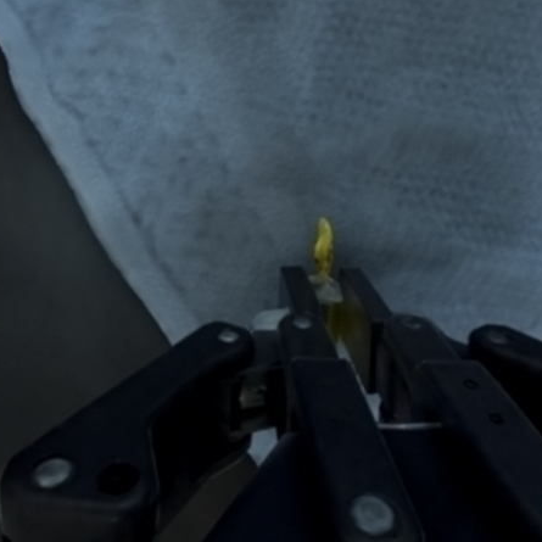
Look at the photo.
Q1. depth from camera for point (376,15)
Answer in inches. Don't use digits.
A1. six inches

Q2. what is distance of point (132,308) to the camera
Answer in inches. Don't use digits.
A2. eight inches

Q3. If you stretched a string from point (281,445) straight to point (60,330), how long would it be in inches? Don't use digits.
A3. five inches

